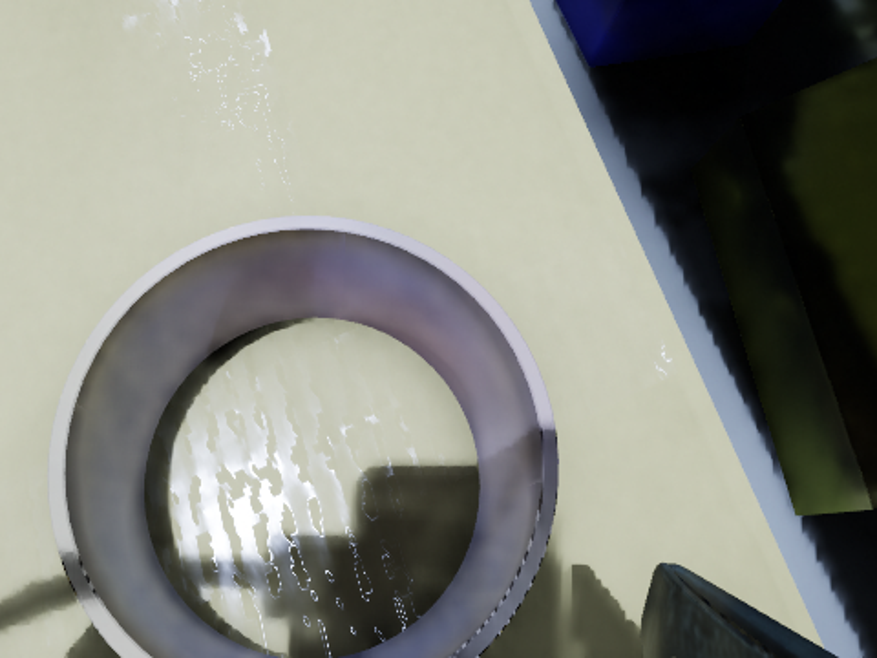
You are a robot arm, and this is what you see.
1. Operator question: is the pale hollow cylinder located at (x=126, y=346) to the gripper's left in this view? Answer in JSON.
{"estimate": true}
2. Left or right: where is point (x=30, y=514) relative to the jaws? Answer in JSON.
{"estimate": "left"}
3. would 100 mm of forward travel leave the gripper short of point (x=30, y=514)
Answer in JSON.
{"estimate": false}
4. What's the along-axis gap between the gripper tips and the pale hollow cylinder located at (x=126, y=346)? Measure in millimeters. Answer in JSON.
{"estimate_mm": 39}
